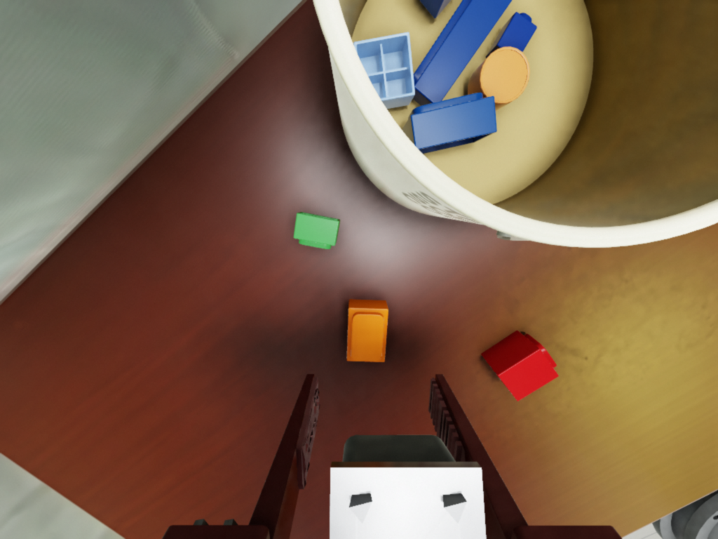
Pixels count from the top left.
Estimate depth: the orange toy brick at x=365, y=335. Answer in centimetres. 21.7 cm
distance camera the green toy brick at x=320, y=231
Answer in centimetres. 20.3 cm
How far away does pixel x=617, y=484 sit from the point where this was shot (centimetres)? 28.9 cm
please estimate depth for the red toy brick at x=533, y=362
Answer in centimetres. 21.5 cm
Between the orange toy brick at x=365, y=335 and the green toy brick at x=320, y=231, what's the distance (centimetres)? 8.7 cm
